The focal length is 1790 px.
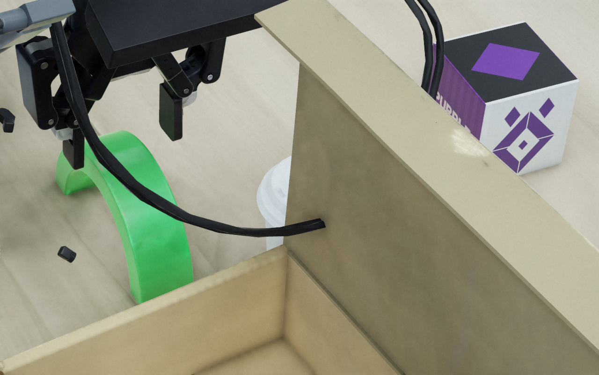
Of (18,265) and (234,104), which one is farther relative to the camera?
(234,104)

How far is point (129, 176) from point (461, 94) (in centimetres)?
37.5

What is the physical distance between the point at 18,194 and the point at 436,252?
0.410 metres

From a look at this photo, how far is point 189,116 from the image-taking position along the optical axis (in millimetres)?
1384

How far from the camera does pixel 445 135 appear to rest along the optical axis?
3.070 feet

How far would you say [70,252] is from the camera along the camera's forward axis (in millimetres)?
1046

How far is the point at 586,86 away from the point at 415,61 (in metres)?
0.139

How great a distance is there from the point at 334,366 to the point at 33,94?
0.260m

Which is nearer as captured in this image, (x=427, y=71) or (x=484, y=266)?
(x=484, y=266)

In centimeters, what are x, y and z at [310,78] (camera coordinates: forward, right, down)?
(106.3, 0.7, -6.4)

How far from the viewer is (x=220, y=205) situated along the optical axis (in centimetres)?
131.1

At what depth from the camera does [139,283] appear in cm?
121.6

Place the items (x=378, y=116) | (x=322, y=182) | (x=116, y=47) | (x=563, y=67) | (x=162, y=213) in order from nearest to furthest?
1. (x=378, y=116)
2. (x=116, y=47)
3. (x=322, y=182)
4. (x=162, y=213)
5. (x=563, y=67)

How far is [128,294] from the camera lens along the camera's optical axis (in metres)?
1.236

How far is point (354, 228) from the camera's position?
3.542ft

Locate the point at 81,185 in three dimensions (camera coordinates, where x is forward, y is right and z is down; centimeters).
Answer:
(130.7, -15.9, -0.2)

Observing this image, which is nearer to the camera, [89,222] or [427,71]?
[427,71]

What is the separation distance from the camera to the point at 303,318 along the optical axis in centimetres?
117.3

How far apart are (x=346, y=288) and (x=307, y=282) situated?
4.4cm

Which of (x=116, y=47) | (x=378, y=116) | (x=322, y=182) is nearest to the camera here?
(x=378, y=116)

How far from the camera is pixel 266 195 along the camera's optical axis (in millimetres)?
1179

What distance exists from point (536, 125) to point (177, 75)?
0.295 meters

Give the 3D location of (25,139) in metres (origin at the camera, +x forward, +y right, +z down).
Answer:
(1.349, -0.206, -0.036)
